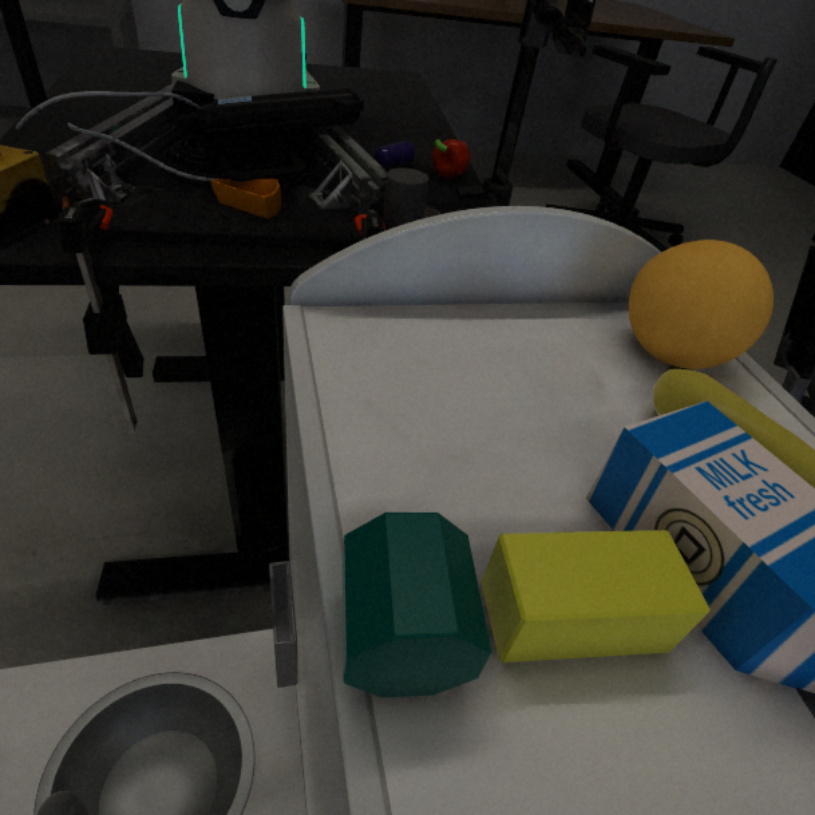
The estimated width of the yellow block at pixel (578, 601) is 4 centimeters.
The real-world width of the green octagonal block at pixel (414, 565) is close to 4 centimeters.
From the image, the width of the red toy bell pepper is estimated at 5 centimeters.
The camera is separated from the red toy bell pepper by 74 centimeters.
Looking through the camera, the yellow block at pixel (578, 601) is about 16 centimeters away.
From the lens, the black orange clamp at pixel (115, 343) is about 55 centimeters away.
